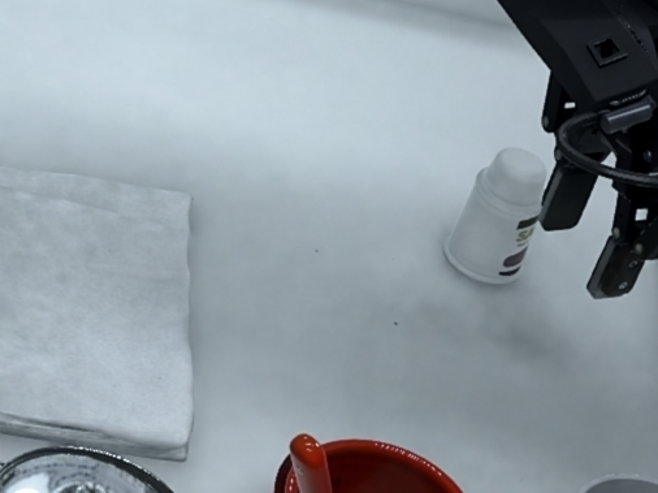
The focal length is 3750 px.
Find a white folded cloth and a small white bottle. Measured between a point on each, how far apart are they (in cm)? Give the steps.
White folded cloth: at (91, 349), depth ≈ 186.1 cm
Small white bottle: at (501, 185), depth ≈ 199.4 cm
Offset across the image ≈ 22.7 cm
Depth offset = 199.4 − 186.1 = 13.3 cm
Distance = √(offset across the image² + depth offset²) = √(22.7² + 13.3²) = 26.3 cm
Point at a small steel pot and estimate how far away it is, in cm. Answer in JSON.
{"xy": [117, 461], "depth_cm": 176.8}
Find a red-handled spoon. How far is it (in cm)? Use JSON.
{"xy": [299, 449], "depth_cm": 162.4}
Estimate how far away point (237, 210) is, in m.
2.014
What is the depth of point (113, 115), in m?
2.056
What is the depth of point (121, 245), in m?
1.918
